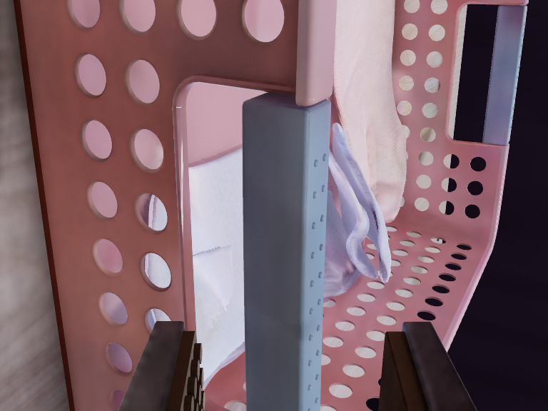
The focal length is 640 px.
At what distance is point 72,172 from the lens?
157mm

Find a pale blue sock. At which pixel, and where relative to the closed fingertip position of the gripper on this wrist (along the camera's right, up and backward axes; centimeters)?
(214,297), offset (-2.5, -0.4, -12.8)

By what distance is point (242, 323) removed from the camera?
0.810 ft

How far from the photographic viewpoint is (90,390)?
182mm

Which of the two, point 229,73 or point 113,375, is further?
point 113,375

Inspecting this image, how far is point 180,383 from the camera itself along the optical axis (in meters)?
0.09

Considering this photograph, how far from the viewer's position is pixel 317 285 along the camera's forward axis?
0.405 ft

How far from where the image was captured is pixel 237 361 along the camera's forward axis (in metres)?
0.27

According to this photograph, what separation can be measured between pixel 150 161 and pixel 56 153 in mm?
46

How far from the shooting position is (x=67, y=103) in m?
0.15

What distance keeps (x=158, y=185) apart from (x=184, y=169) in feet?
0.03

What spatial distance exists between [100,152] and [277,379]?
0.286ft

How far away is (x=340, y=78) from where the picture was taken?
12.94 inches

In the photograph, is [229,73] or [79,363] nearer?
[229,73]

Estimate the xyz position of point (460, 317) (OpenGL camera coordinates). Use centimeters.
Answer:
(9.1, -5.5, -31.4)

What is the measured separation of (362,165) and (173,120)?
0.23m

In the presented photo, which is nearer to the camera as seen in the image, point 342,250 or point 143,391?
point 143,391

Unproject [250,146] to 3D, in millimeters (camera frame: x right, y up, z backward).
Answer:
(-4, 10, -114)
